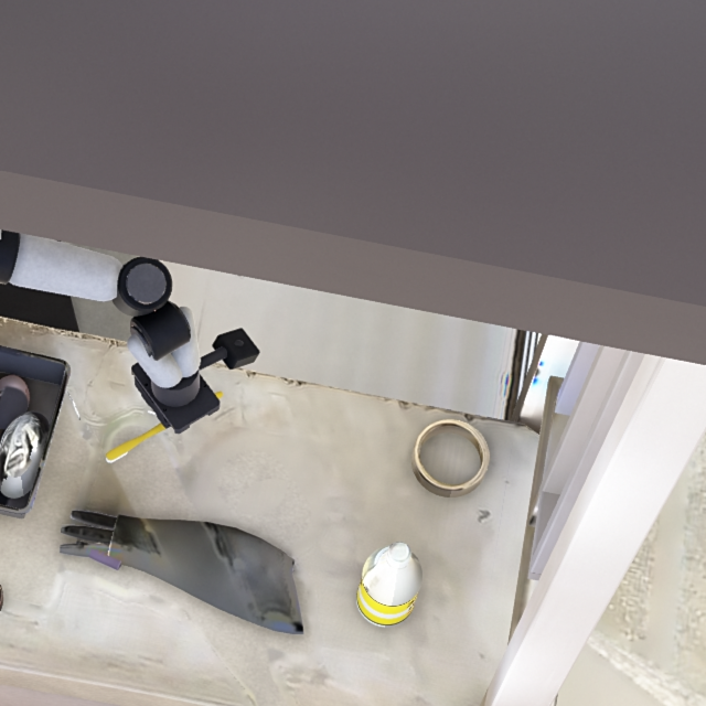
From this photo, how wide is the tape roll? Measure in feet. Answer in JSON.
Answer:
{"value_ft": 0.3}
